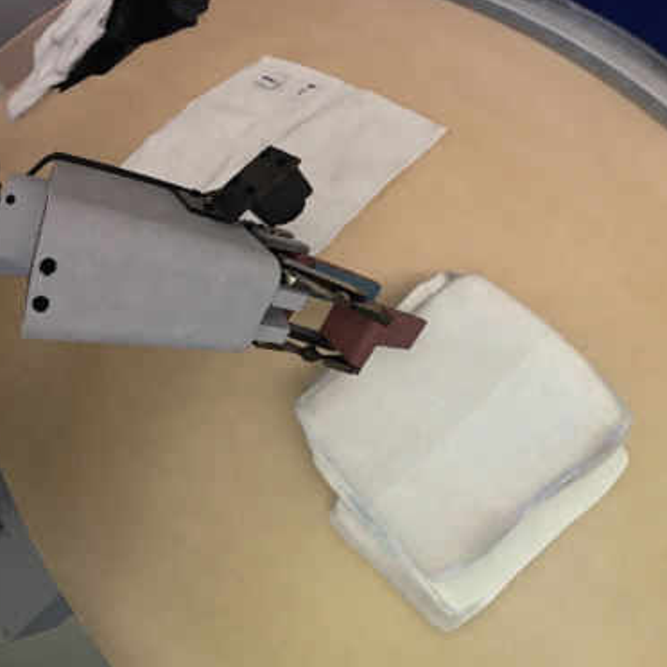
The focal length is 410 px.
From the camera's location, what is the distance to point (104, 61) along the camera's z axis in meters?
0.552

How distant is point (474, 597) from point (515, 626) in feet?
0.247

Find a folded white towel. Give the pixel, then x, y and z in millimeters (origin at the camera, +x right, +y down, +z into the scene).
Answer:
(481, 449), at (88, 67, 223)

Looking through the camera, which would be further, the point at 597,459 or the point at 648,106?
the point at 648,106

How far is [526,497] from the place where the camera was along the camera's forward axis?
0.210 m

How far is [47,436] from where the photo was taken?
0.318 meters

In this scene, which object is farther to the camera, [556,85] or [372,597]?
[556,85]

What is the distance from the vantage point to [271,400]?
0.308 m

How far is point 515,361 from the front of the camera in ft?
0.774

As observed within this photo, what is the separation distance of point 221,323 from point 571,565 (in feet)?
0.976

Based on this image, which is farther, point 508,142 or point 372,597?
point 508,142

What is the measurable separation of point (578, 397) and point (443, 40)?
21.16 inches

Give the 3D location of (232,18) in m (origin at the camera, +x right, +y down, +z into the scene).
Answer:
(-0.187, -0.566, 0.567)

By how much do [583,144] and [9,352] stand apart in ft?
2.280

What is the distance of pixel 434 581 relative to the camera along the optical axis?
0.653ft

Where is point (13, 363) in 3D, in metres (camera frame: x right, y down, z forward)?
(-0.353, 0.020, 0.353)

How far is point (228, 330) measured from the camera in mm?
138

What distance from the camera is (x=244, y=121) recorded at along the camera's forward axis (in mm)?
425
